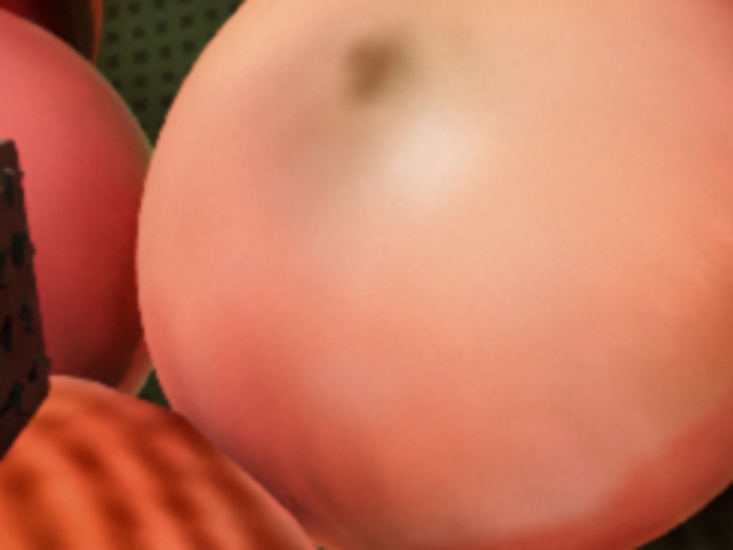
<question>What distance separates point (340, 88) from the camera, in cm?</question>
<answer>Looks like 9.8 cm.</answer>
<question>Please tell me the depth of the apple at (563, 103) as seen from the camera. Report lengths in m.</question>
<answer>0.092 m, roughly.</answer>
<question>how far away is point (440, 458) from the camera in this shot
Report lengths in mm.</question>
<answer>I'd say 96 mm.</answer>
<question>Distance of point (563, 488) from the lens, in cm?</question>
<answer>Point (563, 488) sits about 9.8 cm away.</answer>
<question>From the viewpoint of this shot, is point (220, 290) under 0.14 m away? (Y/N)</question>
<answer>Y.</answer>
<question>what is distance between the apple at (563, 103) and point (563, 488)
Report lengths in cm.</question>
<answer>Around 3.6 cm.</answer>
